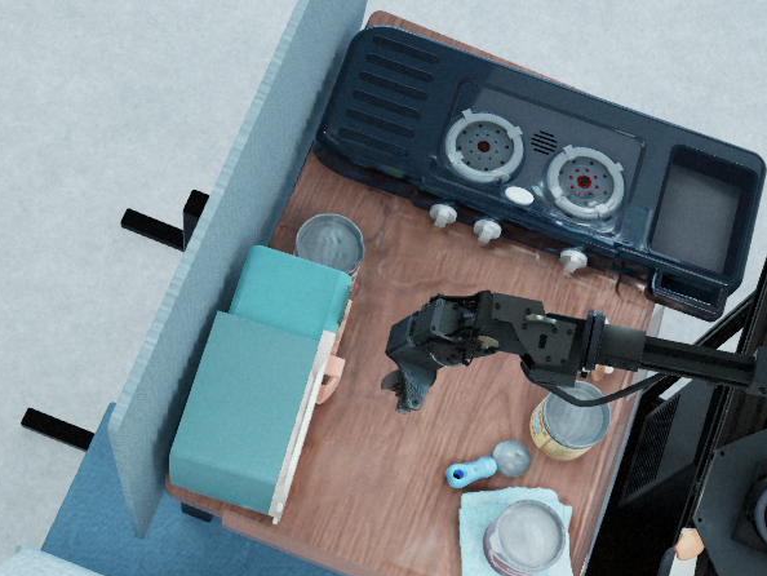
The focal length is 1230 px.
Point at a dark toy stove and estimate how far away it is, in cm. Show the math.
Position in the image: (403, 127)
Endpoints: (329, 94), (751, 243)
Span in the image = sqrt((751 - 329)^2 + (243 - 94)^2) = 448 px
Physical span: about 46.6 cm
Distance = focal length * physical span / span in the image = 1230 * 46.6 / 448 = 127.9 cm
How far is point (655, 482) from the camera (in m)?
1.65
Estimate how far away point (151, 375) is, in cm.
90.5
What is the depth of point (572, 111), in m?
1.29
